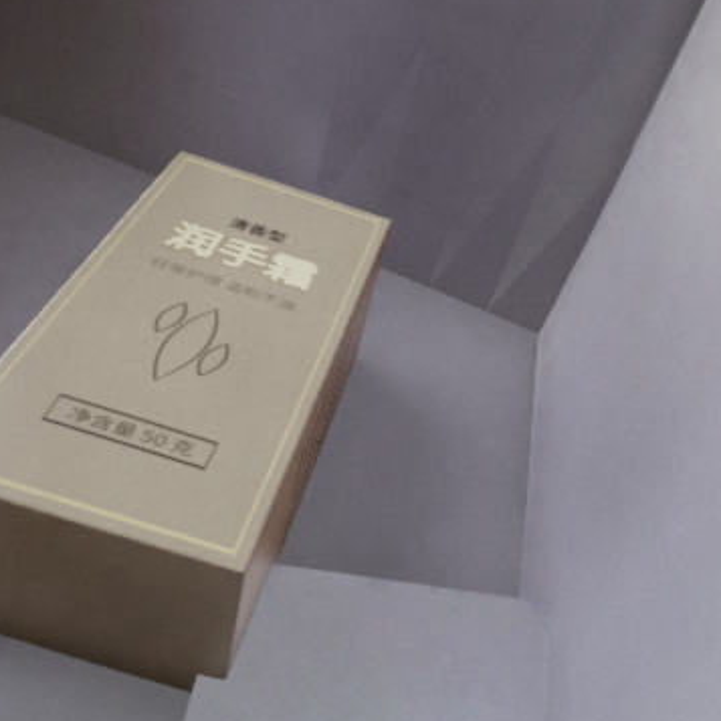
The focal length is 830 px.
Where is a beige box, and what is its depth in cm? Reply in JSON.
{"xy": [215, 404], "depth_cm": 13.7}
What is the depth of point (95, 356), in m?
0.137
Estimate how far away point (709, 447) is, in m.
0.124
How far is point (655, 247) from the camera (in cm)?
17.2
